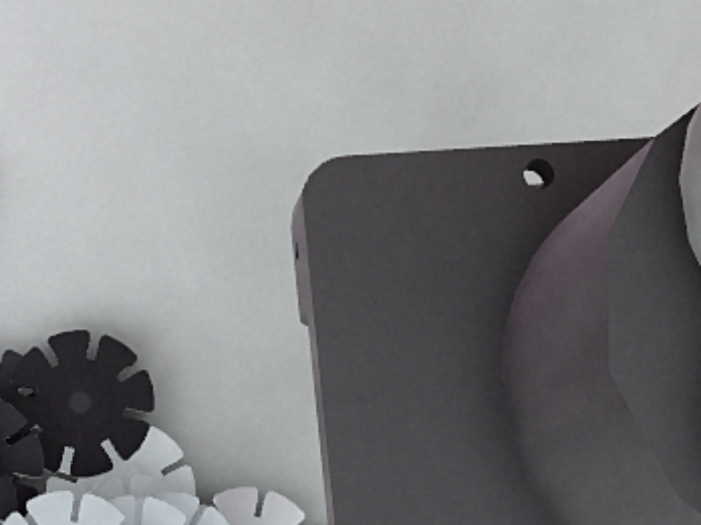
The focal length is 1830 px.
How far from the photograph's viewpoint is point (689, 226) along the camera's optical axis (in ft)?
0.605

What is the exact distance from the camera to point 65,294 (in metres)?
0.403

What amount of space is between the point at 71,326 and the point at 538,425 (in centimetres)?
20.5

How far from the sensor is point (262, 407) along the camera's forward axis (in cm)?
40.5

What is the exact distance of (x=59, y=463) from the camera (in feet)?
1.277

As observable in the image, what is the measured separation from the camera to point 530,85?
432 mm

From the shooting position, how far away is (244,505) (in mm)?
397

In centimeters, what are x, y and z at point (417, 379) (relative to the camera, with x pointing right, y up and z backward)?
(0.8, -1.4, -22.7)

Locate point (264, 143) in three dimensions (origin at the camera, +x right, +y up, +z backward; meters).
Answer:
(-0.020, 0.027, -0.418)

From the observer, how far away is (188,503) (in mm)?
386

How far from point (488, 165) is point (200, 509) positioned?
0.582 feet

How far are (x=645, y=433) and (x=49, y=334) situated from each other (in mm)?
237

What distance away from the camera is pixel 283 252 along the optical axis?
0.413 metres

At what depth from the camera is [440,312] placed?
0.229 metres

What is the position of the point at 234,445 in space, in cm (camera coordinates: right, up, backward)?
(-2.5, -4.0, -40.2)
